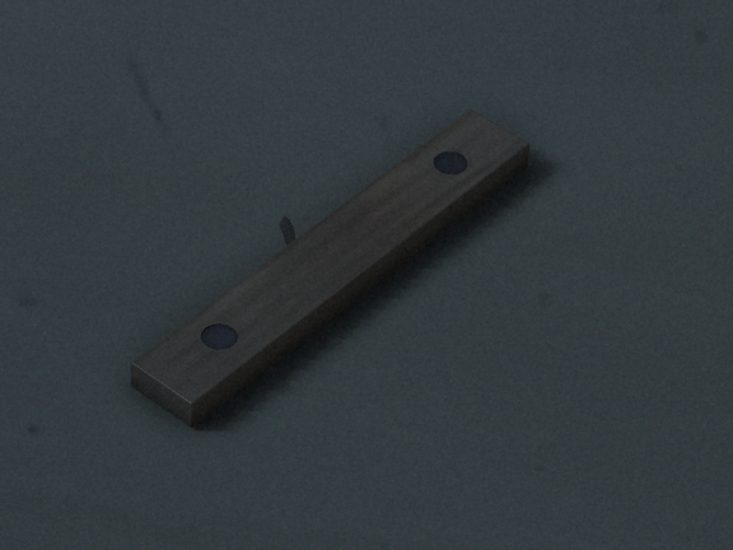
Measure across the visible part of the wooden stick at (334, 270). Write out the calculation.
Physical size: about 1.9 cm
Opposite edges: (305, 231), (356, 299)
Size in pixels = sqrt((356 - 305)^2 + (299 - 231)^2) = 85 px
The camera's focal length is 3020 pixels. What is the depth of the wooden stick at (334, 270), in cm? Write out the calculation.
Distance from the camera = focal length * physical size / size in pixels = 3020 * 1.9 / 85 = 67.5 cm
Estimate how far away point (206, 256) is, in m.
0.648
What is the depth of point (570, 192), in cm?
67.1
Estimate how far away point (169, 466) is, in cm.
60.4
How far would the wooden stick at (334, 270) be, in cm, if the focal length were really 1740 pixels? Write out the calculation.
Distance from the camera = focal length * physical size / size in pixels = 1740 * 1.9 / 85 = 38.9 cm
